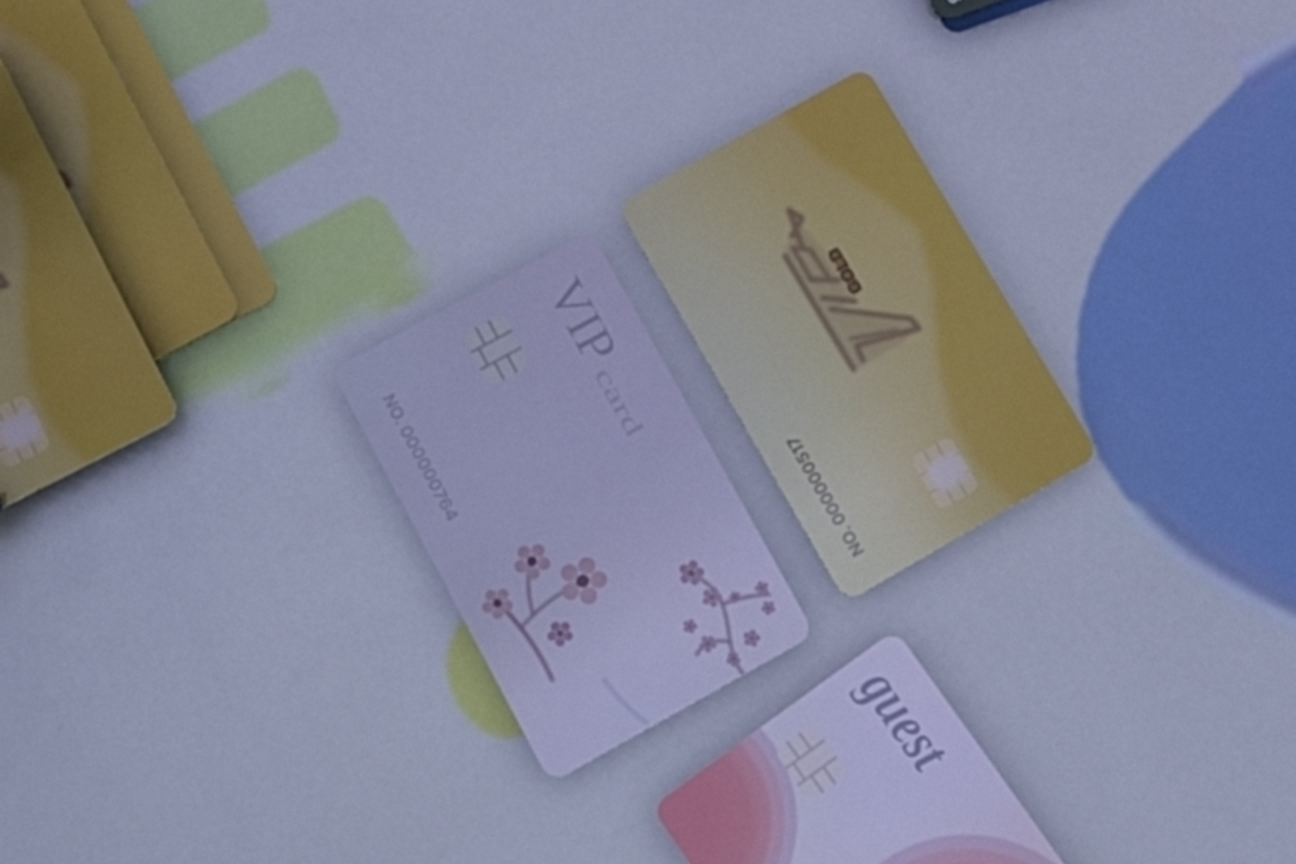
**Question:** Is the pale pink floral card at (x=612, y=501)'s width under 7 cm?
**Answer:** Yep

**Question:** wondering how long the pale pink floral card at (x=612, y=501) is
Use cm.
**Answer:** About 8.6 cm

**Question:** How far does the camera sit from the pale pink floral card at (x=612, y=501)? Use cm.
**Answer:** About 47.2 cm

